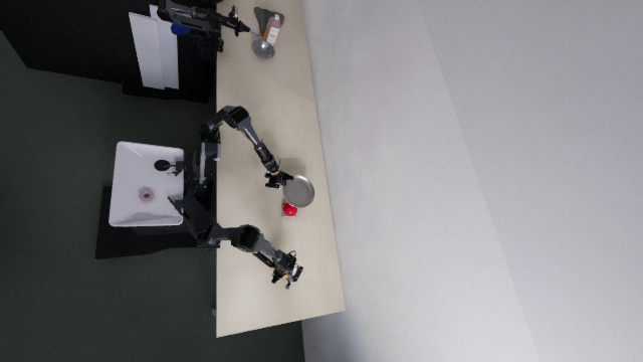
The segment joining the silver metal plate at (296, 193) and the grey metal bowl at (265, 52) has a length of 1.13 m.
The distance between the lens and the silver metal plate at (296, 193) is 1.58 m.
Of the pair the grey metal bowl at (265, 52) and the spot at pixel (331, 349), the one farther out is the grey metal bowl at (265, 52).
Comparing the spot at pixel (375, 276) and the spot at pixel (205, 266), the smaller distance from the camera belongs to the spot at pixel (375, 276).
